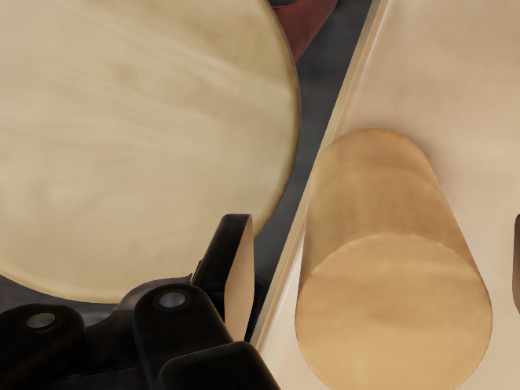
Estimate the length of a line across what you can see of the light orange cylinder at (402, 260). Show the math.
Physical size ≈ 3.7 cm
Opposite edges: (295, 309), (463, 234)
Size in the image = √((463 - 295)² + (309 - 234)²) = 184 px
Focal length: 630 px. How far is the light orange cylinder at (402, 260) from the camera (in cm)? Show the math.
Depth = focal length · physical size / size in the image = 630 · 3.7 / 184 = 12.7 cm
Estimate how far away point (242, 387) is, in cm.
7.2
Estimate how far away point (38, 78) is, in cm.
49.9
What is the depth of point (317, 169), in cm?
18.0
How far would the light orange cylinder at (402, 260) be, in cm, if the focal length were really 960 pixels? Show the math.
Depth = focal length · physical size / size in the image = 960 · 3.7 / 184 = 19.3 cm
